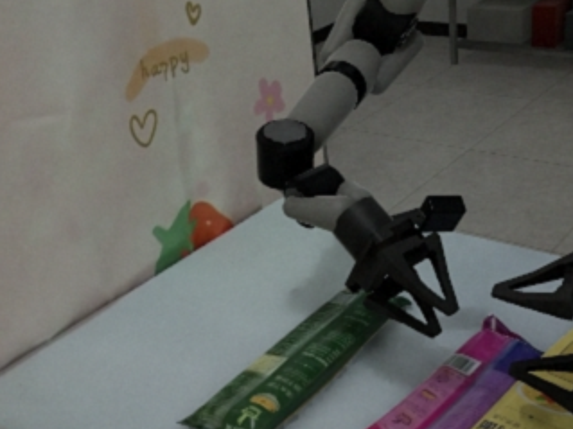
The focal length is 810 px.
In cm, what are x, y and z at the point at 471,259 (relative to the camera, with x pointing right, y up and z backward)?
(24.5, -5.9, -106.0)

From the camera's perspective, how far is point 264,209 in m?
1.274

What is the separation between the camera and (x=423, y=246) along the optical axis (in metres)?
0.774

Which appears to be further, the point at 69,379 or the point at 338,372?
the point at 69,379

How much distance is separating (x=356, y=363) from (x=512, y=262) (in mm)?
278

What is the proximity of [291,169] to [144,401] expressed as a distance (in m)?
0.302

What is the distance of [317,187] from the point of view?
2.767ft

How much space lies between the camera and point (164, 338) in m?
0.991

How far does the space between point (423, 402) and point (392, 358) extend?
0.112 m

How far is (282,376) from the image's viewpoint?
85.3 centimetres

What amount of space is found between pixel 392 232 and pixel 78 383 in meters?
0.416

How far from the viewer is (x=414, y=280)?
754mm

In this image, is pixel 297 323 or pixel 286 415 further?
pixel 297 323

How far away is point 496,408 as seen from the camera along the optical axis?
0.763 metres

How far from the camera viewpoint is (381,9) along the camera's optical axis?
3.356 feet

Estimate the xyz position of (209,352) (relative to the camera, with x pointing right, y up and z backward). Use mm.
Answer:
(-91, -164, -952)

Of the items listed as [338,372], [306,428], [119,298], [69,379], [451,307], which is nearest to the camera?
[451,307]
